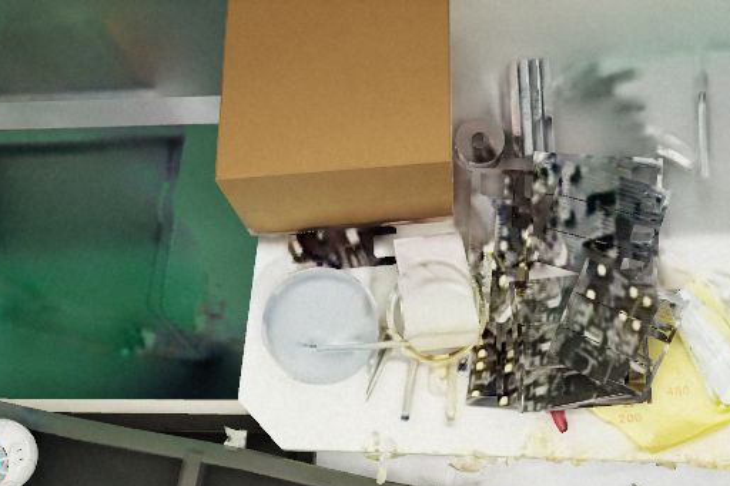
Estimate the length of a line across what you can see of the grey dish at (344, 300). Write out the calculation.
Actual span ≈ 10.7 cm
Edges: (259, 325), (379, 325)
Apparent span = 379 - 259 = 120 px
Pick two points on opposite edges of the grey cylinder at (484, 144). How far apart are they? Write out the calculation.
Actual span ≈ 4.3 cm
Edges: (456, 144), (504, 144)
Apparent span = 504 - 456 = 48 px
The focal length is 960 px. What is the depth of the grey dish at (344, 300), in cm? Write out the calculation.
Distance = focal length × actual span / apparent span = 960 × 10.7 / 120 = 85.6 cm
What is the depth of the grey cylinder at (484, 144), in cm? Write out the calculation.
Distance = focal length × actual span / apparent span = 960 × 4.3 / 48 = 86.0 cm
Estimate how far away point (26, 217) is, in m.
1.016
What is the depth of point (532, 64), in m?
0.885
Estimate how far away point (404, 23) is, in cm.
76.0
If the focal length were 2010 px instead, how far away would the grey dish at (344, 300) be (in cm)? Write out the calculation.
Distance = focal length × actual span / apparent span = 2010 × 10.7 / 120 = 179.2 cm
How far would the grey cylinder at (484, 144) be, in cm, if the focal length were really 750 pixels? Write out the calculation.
Distance = focal length × actual span / apparent span = 750 × 4.3 / 48 = 67.2 cm
